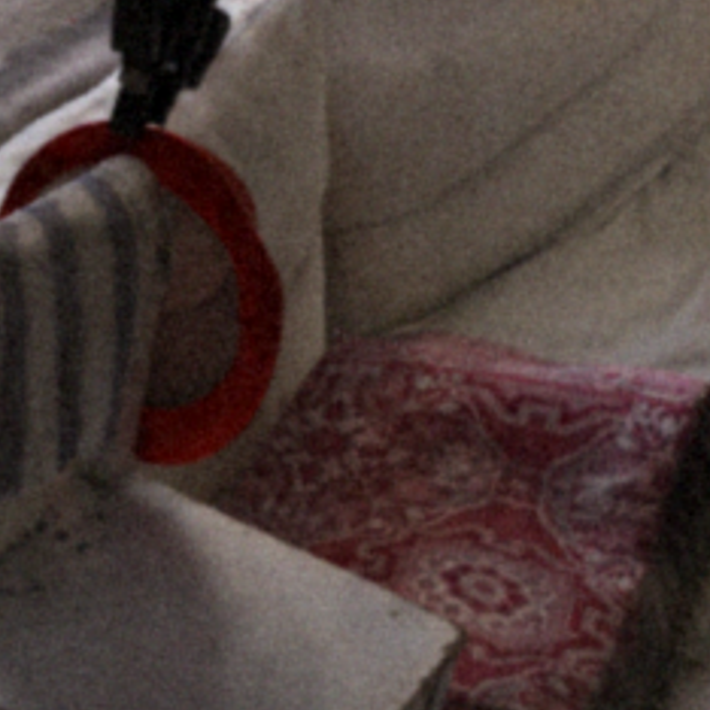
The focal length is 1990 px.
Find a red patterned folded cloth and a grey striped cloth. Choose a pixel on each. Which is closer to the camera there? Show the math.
Red patterned folded cloth: at (538, 474), depth ≈ 159.8 cm
Grey striped cloth: at (74, 268), depth ≈ 114.6 cm
Compare the depths: 114.6 < 159.8
Closer to the camera: grey striped cloth
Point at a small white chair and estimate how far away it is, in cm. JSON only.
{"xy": [259, 693], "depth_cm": 119.9}
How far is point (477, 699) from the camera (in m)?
1.43
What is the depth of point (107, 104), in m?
1.59
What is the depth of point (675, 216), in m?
2.12
